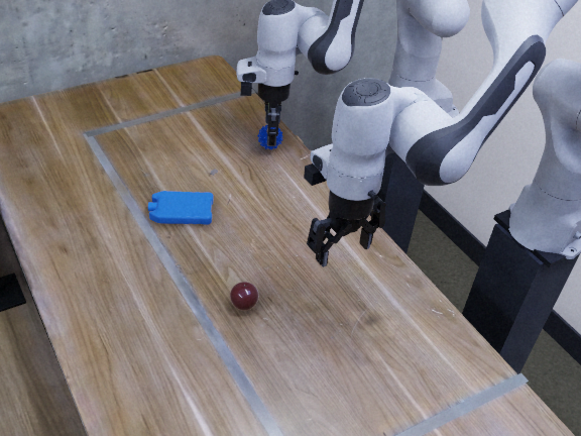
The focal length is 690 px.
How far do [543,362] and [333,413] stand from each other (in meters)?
1.436

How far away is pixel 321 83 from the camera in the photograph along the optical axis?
231.2cm

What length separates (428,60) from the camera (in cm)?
166.9

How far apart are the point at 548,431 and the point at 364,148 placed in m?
0.591

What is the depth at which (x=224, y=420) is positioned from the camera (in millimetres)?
1145

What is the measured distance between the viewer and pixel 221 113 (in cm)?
180.4

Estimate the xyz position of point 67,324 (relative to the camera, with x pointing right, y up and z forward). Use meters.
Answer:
(-0.415, -0.198, 1.268)

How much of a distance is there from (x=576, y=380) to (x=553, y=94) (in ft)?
4.418

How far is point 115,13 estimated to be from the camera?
5.882 feet

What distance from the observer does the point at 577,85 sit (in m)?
1.285

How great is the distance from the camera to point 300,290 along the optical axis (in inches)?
53.91

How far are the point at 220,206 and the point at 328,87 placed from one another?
95.1 centimetres

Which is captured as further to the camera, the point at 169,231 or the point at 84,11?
the point at 84,11

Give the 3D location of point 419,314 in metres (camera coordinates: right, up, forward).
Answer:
(0.251, -0.188, 1.344)

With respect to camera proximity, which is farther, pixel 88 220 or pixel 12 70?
pixel 12 70

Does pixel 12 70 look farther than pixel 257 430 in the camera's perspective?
Yes

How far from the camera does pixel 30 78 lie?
178.5 cm
